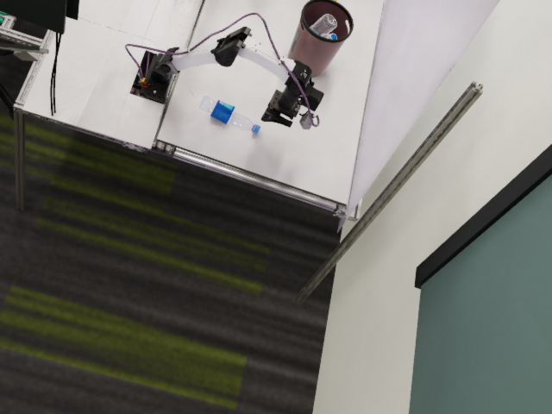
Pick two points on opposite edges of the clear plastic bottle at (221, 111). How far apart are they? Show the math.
Physical span ≈ 21.6 cm
Opposite edges: (201, 103), (256, 126)
Span in the image = √((256 − 201)² + (126 − 103)²) = 60 px
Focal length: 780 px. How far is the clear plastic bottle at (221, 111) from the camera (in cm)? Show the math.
Distance = focal length × physical span ÷ span in the image = 780 × 21.6 ÷ 60 = 280.8 cm
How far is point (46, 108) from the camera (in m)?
2.634
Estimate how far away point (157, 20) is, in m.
2.932
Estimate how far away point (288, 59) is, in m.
2.510
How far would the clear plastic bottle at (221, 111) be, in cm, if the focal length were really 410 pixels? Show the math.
Distance = focal length × physical span ÷ span in the image = 410 × 21.6 ÷ 60 = 147.6 cm
